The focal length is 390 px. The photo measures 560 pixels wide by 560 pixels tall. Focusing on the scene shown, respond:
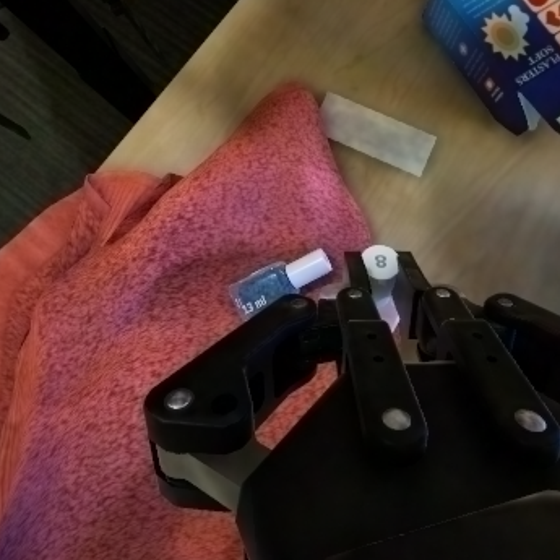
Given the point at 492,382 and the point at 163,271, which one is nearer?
the point at 492,382

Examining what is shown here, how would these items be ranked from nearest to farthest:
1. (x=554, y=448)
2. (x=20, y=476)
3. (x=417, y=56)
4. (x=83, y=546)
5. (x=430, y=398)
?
(x=554, y=448)
(x=430, y=398)
(x=20, y=476)
(x=83, y=546)
(x=417, y=56)

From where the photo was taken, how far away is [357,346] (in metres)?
0.096

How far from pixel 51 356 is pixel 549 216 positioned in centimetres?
36.1

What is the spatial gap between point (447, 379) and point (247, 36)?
0.323 meters

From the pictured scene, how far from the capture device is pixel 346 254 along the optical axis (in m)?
0.165

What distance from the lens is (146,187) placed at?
11.62 inches

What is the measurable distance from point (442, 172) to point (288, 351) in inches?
8.92

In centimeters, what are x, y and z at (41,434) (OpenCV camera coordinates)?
(-13.6, 8.7, 25.3)

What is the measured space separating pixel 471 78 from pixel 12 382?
1.337ft

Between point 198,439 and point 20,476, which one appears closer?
point 198,439

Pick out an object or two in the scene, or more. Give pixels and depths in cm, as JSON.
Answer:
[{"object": "white strip", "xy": [377, 140], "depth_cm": 29.1}]

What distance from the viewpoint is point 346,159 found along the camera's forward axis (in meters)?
0.296

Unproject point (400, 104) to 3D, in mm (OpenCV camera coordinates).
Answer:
(97, -141, 292)

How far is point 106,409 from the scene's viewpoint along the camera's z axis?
266 millimetres

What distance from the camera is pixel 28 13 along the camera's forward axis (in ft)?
1.584

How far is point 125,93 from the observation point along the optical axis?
672 millimetres

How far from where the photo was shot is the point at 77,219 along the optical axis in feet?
0.972
